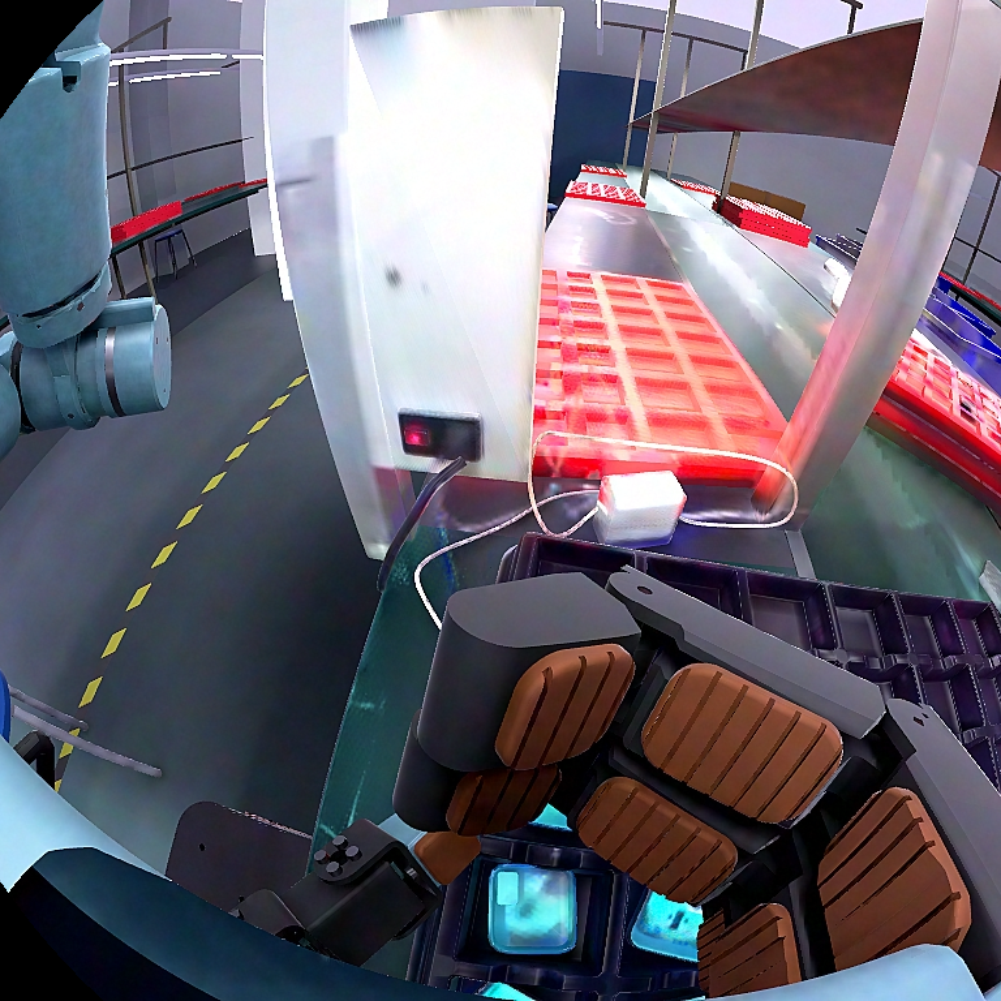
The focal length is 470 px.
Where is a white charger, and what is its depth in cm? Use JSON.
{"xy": [644, 505], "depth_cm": 31.5}
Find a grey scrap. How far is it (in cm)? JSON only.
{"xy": [992, 585], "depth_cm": 34.1}
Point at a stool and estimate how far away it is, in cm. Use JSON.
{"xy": [94, 747], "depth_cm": 50.2}
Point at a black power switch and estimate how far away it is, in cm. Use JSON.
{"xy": [424, 424], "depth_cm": 25.6}
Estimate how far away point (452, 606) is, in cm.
4.7
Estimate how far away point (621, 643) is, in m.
0.053
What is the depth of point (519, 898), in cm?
15.5
